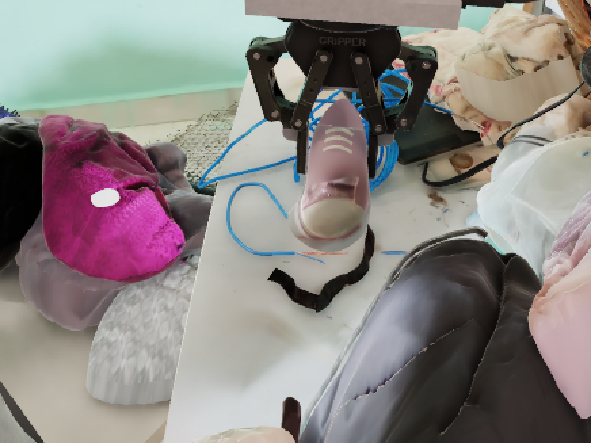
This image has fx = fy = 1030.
The segment joining the magenta cloth at (92, 229) and the pink fabric at (568, 342) has a length of 86.7cm.
In this image, the depth of the point at (471, 65) is roughly 104.3cm.
Comparing the magenta cloth at (92, 229) and the pink fabric at (568, 342), the more distant object is the magenta cloth.
Checking the point at (439, 340) against the black strip at (307, 296), the one with less depth is the point at (439, 340).
From the point at (553, 194) to the black strip at (307, 296) it is 25.4cm.
Measured from the camera, the pale pink sneaker at (338, 163) is 76.0cm away.
